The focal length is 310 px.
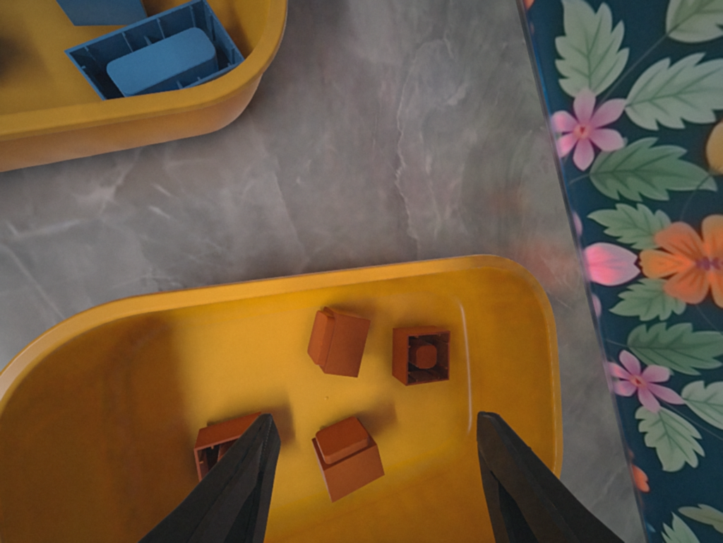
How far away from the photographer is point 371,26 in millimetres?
201

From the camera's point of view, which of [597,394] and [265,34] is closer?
[265,34]

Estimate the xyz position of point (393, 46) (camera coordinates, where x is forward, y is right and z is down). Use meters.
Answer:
(0.207, 0.021, -0.150)

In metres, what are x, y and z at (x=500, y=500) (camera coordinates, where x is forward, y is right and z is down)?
(0.080, 0.036, 0.059)

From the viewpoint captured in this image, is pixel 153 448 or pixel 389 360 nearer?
pixel 153 448

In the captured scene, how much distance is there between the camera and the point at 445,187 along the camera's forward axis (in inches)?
8.84

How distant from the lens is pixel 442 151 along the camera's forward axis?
0.730 feet

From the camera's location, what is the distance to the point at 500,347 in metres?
0.208

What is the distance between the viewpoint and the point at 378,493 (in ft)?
0.667

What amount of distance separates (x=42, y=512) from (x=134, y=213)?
12.6cm

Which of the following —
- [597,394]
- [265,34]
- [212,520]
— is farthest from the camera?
[597,394]

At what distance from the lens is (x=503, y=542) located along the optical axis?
0.078 metres

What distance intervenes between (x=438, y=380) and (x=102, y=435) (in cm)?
18.0

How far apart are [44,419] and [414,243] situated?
20.1cm

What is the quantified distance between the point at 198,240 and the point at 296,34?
13.4 cm

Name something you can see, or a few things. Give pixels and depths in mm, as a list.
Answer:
- reddish-brown toy brick (343,447): 170 mm
- brown toy brick (423,353): 194 mm

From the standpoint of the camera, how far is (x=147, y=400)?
6.35 inches

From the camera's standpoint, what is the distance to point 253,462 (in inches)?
3.01
